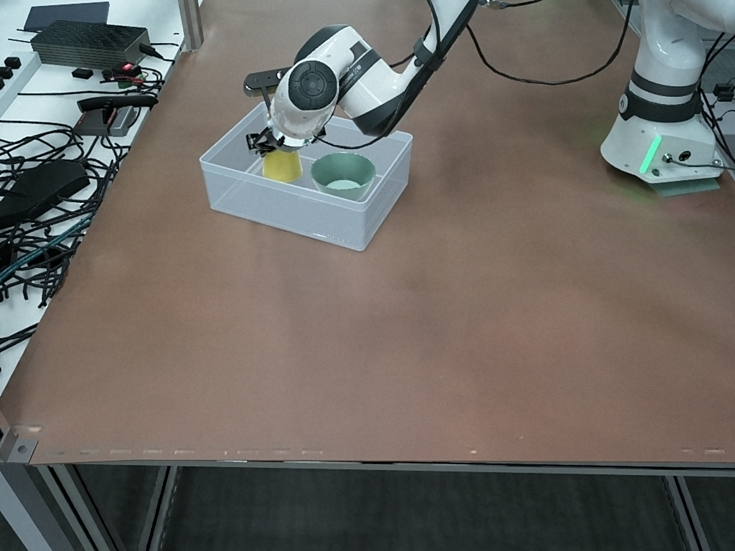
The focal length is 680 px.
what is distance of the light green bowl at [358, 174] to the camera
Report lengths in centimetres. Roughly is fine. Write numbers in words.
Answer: One hundred twenty-nine centimetres.
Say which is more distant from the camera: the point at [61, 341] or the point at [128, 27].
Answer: The point at [128, 27].
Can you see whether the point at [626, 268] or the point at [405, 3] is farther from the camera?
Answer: The point at [405, 3].
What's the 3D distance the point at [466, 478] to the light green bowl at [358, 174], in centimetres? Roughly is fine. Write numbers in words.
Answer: Eighty-five centimetres.
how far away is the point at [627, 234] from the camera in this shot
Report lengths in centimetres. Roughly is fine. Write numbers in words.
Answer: One hundred twenty centimetres.
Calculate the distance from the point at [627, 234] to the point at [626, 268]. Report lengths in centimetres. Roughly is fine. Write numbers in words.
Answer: Nine centimetres.
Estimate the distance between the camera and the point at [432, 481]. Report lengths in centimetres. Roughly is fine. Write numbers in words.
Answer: One hundred sixty-nine centimetres.
